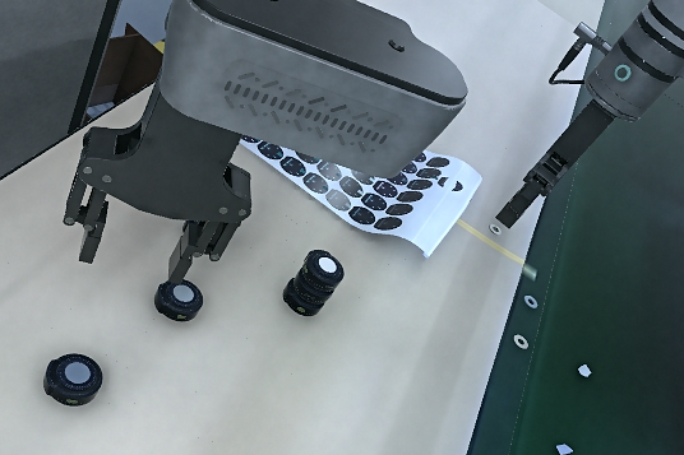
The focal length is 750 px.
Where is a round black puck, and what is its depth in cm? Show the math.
Pixel: (79, 375)
Edges: (47, 366), (98, 391)
Size in the image = √((98 − 47)² + (391 − 366)²) = 57 px
True size ≈ 3.1 cm
Distance = focal length × true size / size in the image = 750 × 3.1 / 57 = 40.8 cm
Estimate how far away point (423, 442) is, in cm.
51.6
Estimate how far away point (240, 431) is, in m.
0.457
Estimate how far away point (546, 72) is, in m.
1.105
